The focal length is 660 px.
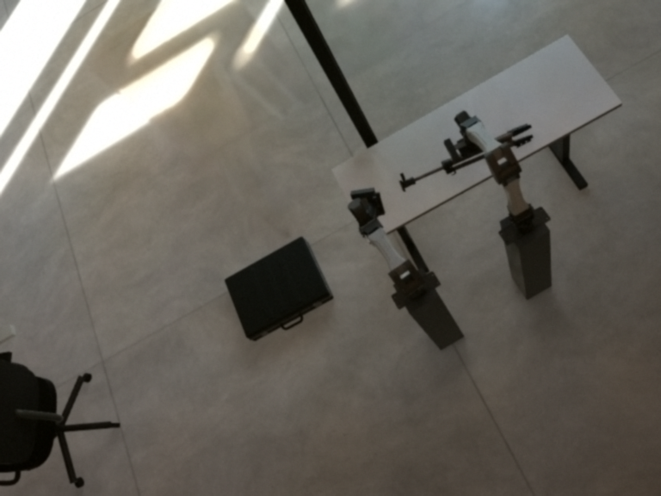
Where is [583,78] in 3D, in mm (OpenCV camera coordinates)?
(1081, -721, 2820)

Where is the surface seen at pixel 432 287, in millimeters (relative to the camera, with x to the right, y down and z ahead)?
(410, 157, 2656)

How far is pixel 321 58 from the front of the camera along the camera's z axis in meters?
2.57

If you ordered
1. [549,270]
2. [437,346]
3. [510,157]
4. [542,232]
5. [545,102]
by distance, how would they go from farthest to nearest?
1. [437,346]
2. [549,270]
3. [545,102]
4. [542,232]
5. [510,157]

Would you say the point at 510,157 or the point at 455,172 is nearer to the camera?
the point at 510,157

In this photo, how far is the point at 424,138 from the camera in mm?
2963

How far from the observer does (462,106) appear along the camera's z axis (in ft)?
9.70

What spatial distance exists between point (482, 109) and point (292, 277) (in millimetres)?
1378

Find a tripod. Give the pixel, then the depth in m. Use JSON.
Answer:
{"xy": [448, 162], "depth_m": 2.707}

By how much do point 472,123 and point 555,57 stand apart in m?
0.74

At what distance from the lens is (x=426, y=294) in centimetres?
265.6

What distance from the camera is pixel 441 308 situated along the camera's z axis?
2790 millimetres

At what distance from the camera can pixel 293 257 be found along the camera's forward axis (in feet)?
12.07

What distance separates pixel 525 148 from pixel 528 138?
0.264 feet

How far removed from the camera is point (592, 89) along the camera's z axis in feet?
9.16

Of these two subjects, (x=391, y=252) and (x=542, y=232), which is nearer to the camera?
(x=391, y=252)

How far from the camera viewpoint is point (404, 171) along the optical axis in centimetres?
293.9

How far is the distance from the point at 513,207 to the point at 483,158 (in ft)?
1.16
